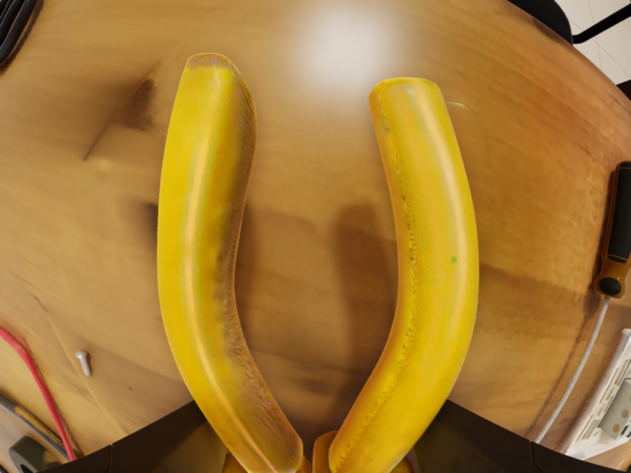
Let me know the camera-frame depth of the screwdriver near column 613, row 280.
68 millimeters
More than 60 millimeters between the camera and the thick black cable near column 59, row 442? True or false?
True
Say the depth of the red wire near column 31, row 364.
80 millimeters
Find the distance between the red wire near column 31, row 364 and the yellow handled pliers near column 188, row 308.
131 millimeters
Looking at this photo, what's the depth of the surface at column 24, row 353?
79 millimeters
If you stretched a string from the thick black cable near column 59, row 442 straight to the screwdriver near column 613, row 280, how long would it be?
271 millimeters
